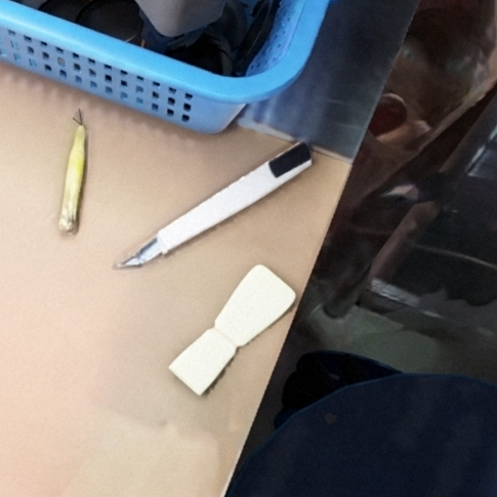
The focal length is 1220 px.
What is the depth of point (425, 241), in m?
1.329
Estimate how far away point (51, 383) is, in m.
0.775
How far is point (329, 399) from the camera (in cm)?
127.0
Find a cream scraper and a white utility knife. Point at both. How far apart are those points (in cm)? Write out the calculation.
Cream scraper: at (202, 363), depth: about 78.1 cm
White utility knife: at (164, 244), depth: about 81.6 cm
Offset in the image plane: about 7.9 cm
Depth offset = 81.6 - 78.1 = 3.5 cm
Straight-line distance = sqrt(offset in the image plane^2 + depth offset^2) = sqrt(7.9^2 + 3.5^2) = 8.6 cm
